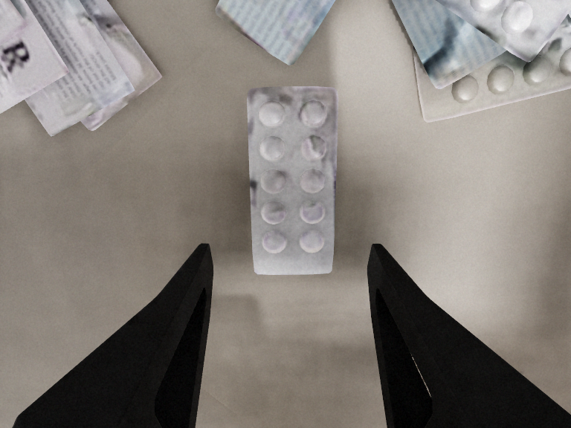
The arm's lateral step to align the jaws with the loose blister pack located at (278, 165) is 0.5 cm to the left.
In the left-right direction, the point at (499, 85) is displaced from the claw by 7.8 cm to the right.
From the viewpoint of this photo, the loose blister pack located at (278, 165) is 16.6 cm away.
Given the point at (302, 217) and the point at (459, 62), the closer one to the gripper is the point at (302, 217).
